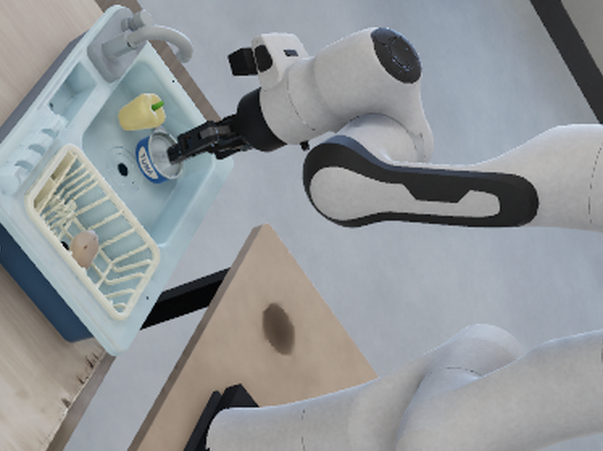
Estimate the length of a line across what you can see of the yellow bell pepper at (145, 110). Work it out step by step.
Real span: about 5.7 cm
Endpoints: (117, 114), (162, 109)
Span in the image = sqrt((162 - 117)^2 + (114 - 109)^2) = 45 px
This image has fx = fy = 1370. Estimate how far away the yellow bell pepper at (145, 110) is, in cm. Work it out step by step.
Distance from the camera = focal length * real span / span in the image = 1370 * 5.7 / 45 = 173.5 cm
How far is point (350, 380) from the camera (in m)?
2.080
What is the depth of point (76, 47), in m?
1.634
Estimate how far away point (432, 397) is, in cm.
151.2
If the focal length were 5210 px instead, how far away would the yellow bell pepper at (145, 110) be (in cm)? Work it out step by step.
Distance from the camera = focal length * real span / span in the image = 5210 * 5.7 / 45 = 659.9 cm
